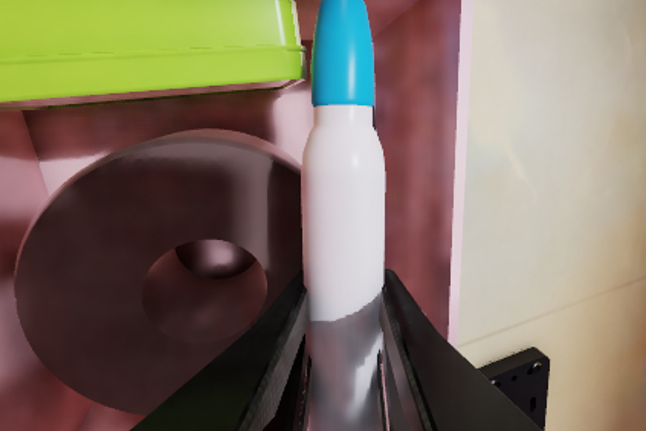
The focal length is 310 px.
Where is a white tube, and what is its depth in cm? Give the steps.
Location: (353, 343)
Opposite edges: (306, 299), (379, 299)
Size in pixels = 379 - 306 = 73 px
Actual size ≈ 1.9 cm
Depth = focal length · actual size / size in pixels = 310 · 1.9 / 73 = 8.1 cm
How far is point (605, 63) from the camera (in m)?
0.200
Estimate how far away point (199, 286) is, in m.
0.142
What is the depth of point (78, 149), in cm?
12.4
